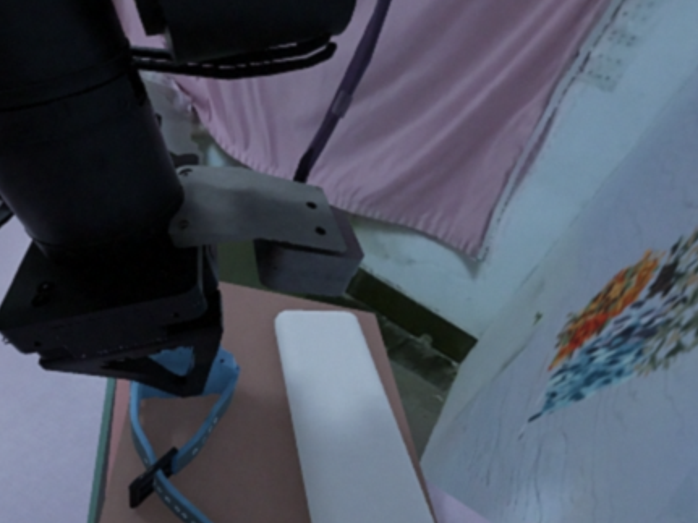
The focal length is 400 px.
Input: How far does the camera sit from the surface at (198, 5)?
1) 69 millimeters
2) 111 millimeters
Output: 2
Input: How far does the camera sit from the white case at (342, 410)?
1) 254 millimeters
2) 1040 millimeters
3) 514 millimeters
4) 2106 millimeters
Output: 1
Input: How far does the camera sit from the surface at (381, 350)?
1) 336 millimeters
2) 494 millimeters
Output: 1
Input: How far does the camera sit from the surface at (353, 237)?
1) 185 millimeters
2) 325 millimeters
Output: 1
Input: How far does the camera sit from the surface at (190, 391)?
1) 207 millimeters
2) 109 millimeters
Output: 1
Input: How far does the camera sit from the surface at (366, 329)?
1) 711 millimeters
2) 350 millimeters
Output: 2
